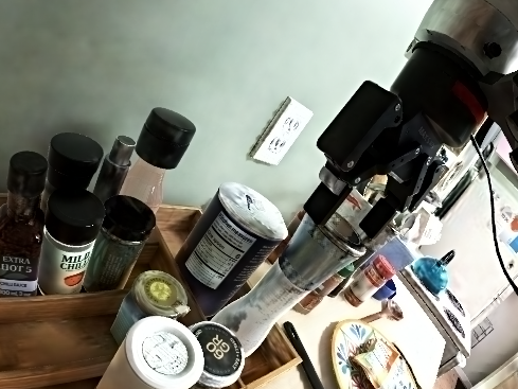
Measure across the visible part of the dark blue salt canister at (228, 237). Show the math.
Physical size ≈ 12.7 cm
Endpoints: (187, 284), (264, 198)
Size in pixels = √((264 - 187)² + (284 - 198)²) = 115 px
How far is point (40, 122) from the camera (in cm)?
25.3
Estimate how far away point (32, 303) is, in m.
0.206
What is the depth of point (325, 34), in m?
0.327
